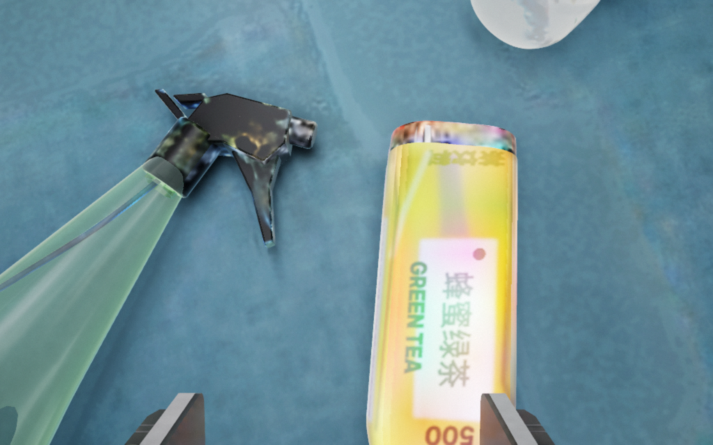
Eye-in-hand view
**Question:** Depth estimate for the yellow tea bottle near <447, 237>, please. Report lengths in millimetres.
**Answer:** The yellow tea bottle near <447, 237> sits about 264 millimetres away.

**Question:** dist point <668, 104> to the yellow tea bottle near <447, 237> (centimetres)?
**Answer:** Around 17.4 centimetres.

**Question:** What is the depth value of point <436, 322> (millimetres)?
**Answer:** It's roughly 255 millimetres from the lens.

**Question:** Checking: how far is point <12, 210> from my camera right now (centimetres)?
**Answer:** That's 33.6 centimetres.

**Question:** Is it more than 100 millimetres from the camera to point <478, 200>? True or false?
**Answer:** true

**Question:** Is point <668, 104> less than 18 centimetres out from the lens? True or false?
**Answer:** false

